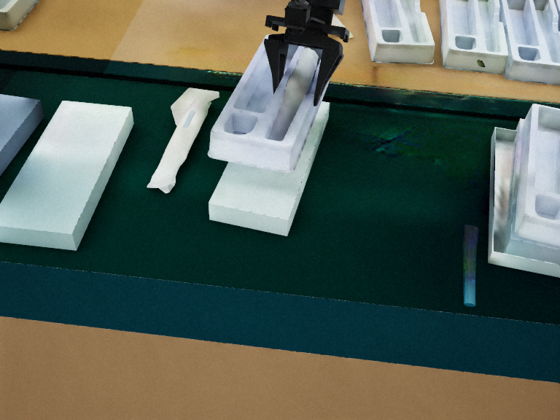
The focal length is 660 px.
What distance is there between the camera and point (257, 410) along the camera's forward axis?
67.1cm

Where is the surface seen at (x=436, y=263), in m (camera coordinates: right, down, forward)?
(0.200, 0.068, 0.836)

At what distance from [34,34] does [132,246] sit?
1.806 feet

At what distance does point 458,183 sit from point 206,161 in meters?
0.367

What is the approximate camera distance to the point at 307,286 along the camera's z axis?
31.59 inches

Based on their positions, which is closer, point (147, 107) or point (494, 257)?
point (494, 257)

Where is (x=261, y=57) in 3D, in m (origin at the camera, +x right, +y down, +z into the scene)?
(-0.026, -0.211, 0.912)

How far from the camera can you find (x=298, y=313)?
29.99 inches

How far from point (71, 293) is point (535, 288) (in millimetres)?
564

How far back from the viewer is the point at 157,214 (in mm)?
881

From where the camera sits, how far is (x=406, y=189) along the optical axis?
36.78 inches

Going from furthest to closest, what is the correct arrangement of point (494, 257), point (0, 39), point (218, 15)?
point (218, 15) → point (0, 39) → point (494, 257)

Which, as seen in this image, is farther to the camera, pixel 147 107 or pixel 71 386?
pixel 147 107

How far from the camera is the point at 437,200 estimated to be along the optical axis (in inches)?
36.19

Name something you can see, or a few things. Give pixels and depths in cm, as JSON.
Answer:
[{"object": "pale rectangular box", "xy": [81, 160], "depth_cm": 90.3}, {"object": "white box", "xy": [510, 249], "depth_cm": 83.9}, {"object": "white tray", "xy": [402, 29], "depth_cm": 116.0}]

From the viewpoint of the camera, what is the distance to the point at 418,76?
3.676 feet

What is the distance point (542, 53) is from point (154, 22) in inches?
27.21

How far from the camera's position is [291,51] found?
96.0 centimetres
